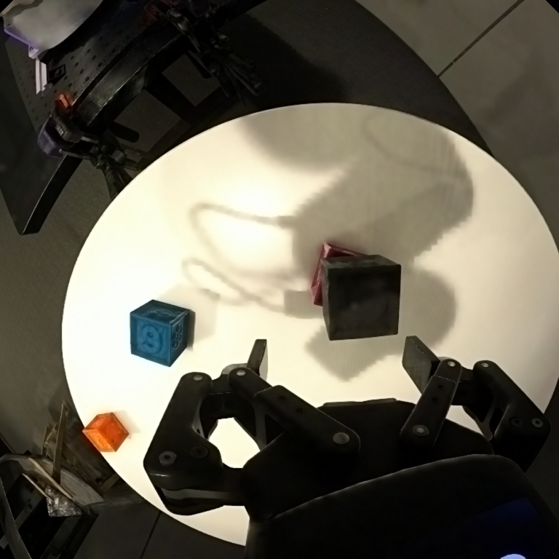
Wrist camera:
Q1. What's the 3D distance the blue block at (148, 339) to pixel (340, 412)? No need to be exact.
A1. 25 cm

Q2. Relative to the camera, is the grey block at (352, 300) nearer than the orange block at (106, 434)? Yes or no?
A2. Yes

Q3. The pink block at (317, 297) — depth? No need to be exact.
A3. 24 cm

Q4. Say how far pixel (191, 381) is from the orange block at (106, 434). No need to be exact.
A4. 41 cm

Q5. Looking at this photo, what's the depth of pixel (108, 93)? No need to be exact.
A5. 23 cm

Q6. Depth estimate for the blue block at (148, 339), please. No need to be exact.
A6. 27 cm

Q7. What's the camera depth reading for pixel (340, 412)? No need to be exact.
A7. 9 cm

